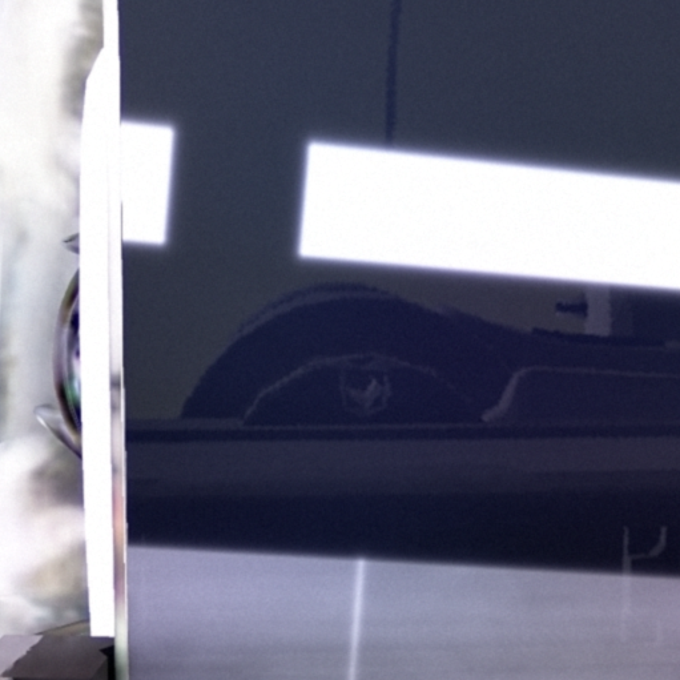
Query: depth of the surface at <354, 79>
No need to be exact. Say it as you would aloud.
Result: four inches
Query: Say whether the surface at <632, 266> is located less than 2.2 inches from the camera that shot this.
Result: nope
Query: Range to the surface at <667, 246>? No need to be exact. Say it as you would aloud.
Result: four inches
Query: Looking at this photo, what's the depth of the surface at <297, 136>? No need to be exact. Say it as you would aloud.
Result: four inches
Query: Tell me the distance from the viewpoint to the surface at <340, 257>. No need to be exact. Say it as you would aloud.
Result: four inches
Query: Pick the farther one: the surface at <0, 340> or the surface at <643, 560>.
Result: the surface at <0, 340>
